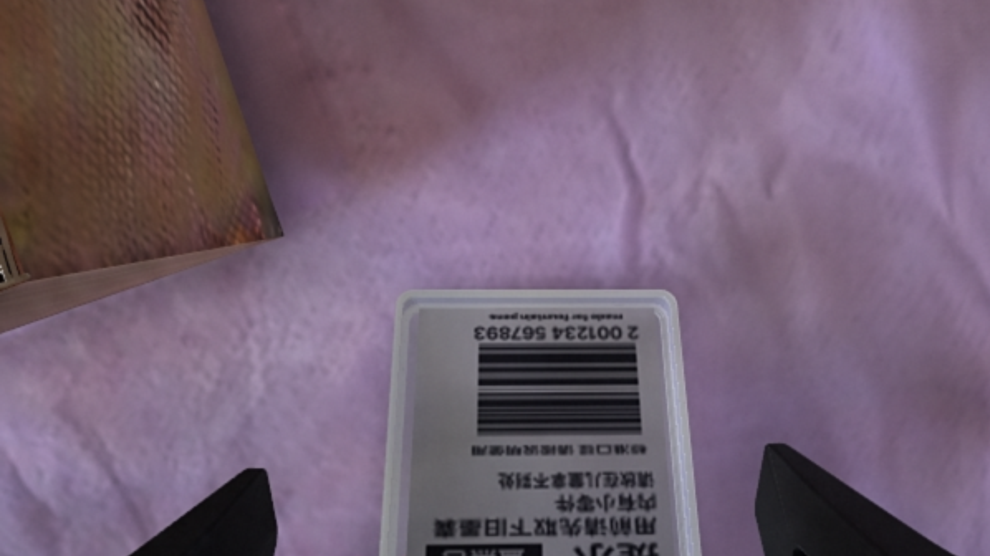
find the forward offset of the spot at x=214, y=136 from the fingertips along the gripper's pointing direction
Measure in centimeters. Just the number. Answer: 2.9
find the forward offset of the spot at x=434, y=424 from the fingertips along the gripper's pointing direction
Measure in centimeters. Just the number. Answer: 1.3
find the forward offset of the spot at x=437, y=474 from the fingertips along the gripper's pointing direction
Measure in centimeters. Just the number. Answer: 0.7
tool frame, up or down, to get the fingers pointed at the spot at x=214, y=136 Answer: up
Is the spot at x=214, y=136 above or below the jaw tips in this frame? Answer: above
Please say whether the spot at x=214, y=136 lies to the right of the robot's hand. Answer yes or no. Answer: no
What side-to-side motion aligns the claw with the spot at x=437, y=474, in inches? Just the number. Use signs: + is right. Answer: -0.5
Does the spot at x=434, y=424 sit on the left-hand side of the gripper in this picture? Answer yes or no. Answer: yes
